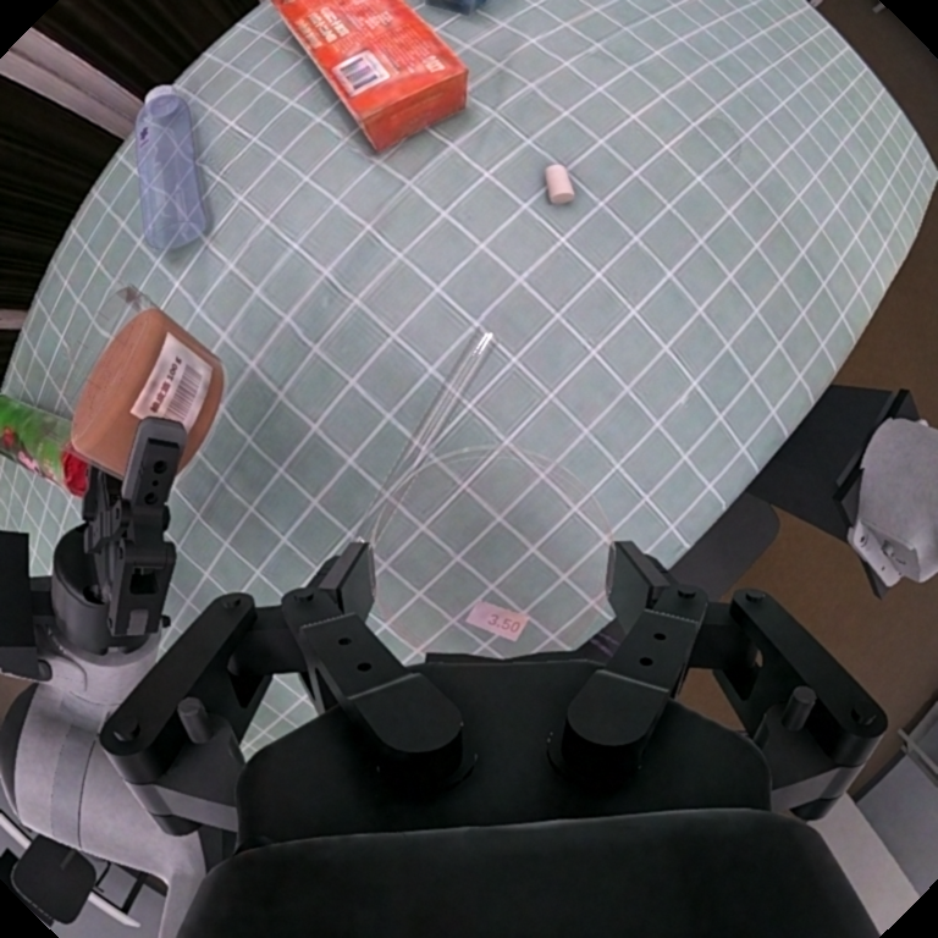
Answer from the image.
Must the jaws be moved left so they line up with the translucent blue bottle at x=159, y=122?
yes
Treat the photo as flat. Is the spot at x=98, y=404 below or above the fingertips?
above
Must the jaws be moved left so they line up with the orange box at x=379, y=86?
yes
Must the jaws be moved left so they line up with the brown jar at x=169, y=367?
yes
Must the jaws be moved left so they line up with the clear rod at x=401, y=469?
yes
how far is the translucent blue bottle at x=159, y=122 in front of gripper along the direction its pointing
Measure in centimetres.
12.6 centimetres
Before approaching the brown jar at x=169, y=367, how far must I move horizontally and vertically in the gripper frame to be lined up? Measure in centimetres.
left: 13.0 centimetres and up: 7.4 centimetres
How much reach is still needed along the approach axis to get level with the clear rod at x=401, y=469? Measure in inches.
6.4 inches
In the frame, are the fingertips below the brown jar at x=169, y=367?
yes
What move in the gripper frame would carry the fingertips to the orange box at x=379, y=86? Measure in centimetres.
left: 7.2 centimetres, up: 27.9 centimetres and forward: 12.3 centimetres
